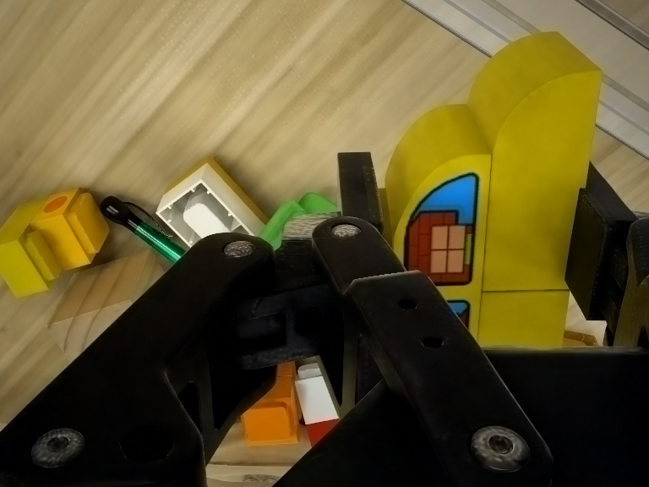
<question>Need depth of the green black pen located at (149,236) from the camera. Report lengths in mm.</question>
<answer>397 mm</answer>
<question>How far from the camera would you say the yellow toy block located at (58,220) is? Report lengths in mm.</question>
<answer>375 mm</answer>
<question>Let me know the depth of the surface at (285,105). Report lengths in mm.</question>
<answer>376 mm</answer>
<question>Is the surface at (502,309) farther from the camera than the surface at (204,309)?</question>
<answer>Yes</answer>
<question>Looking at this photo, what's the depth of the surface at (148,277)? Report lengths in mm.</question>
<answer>406 mm</answer>
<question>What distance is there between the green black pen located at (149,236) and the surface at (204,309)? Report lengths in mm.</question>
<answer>302 mm</answer>
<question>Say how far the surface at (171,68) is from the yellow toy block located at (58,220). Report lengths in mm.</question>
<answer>97 mm</answer>
